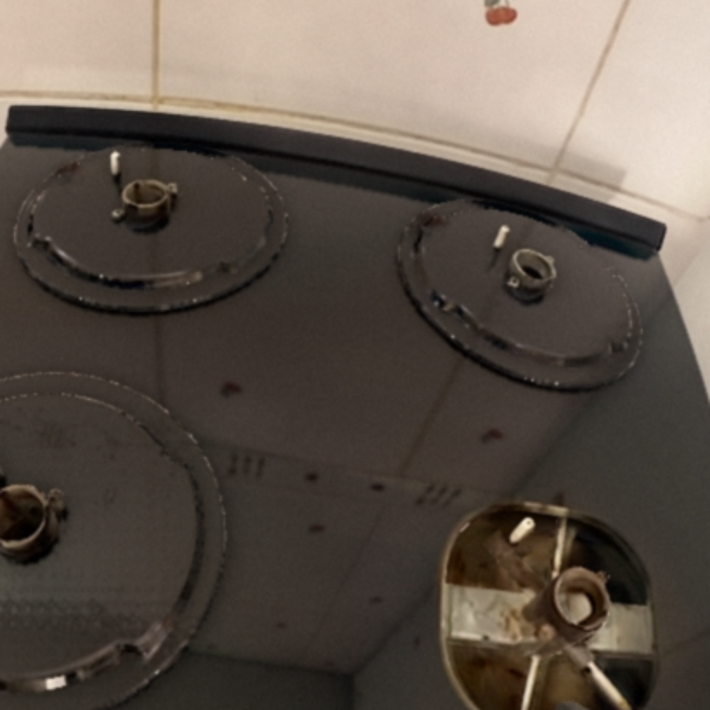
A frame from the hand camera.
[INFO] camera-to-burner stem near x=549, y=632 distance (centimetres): 25
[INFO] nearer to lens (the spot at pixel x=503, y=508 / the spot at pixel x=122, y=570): spot at pixel x=122, y=570
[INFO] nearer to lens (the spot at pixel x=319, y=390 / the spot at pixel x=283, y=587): spot at pixel x=283, y=587
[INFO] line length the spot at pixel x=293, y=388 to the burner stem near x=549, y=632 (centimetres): 16
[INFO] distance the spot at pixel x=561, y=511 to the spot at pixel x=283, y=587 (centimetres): 14
